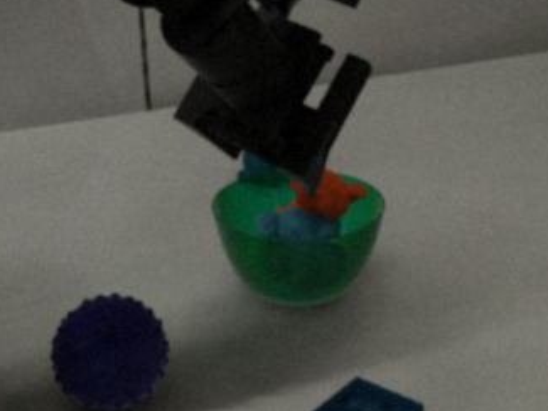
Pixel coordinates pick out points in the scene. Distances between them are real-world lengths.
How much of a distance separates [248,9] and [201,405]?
29.4cm

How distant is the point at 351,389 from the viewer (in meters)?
0.664

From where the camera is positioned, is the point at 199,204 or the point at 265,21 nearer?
the point at 265,21

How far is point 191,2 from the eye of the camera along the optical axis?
0.604 metres

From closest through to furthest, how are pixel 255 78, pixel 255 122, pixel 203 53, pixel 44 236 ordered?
pixel 203 53 < pixel 255 78 < pixel 255 122 < pixel 44 236

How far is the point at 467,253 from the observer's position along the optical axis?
37.64 inches

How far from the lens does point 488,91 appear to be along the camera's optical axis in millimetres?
1406

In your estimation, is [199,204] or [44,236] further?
[199,204]

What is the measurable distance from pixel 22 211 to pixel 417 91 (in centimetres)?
60.6

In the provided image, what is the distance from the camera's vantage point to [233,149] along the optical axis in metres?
0.821

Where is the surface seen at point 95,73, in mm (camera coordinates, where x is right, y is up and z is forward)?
(-232, 172, 1306)

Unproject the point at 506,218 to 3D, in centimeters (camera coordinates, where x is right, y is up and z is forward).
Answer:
(24.0, -1.3, 102.6)

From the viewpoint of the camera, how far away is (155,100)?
135.4 cm

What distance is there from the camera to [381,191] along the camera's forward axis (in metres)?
1.094

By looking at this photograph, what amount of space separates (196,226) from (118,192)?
0.127 meters

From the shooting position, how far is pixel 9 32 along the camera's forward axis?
1.242 meters

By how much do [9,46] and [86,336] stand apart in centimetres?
65.2
